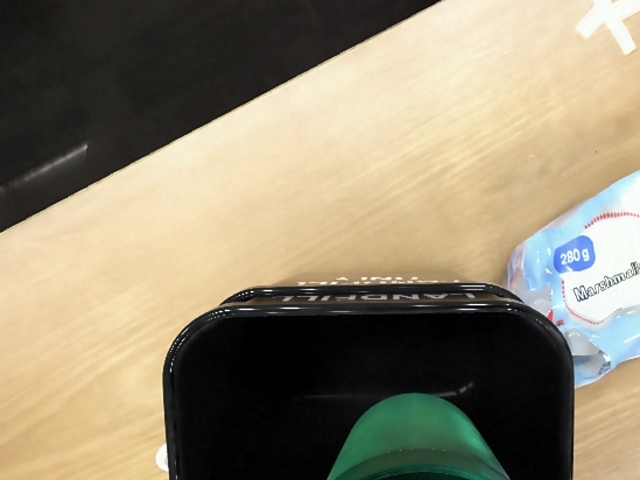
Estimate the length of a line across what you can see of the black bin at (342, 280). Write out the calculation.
Physical size ≈ 14.0 cm
Opposite edges: (246, 288), (499, 286)
Size in the image = √((499 - 246)² + (288 - 286)²) = 253 px
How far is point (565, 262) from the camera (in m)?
0.376
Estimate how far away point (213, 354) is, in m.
0.297
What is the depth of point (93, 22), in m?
1.154
